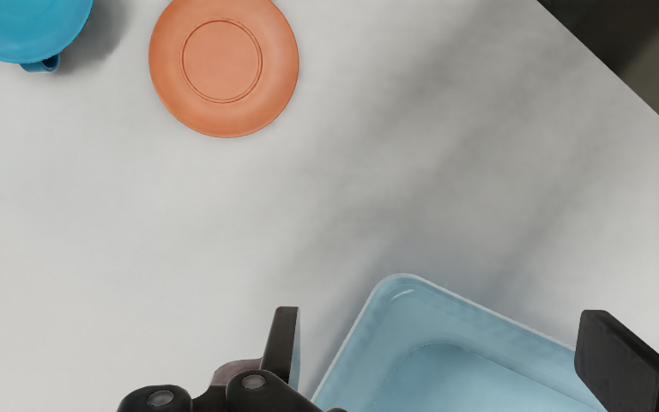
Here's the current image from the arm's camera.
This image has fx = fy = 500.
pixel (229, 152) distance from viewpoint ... 33.8 centimetres.
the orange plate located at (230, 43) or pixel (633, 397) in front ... Pixel (633, 397).
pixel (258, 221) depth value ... 34.6 centimetres.
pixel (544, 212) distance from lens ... 34.0 centimetres.
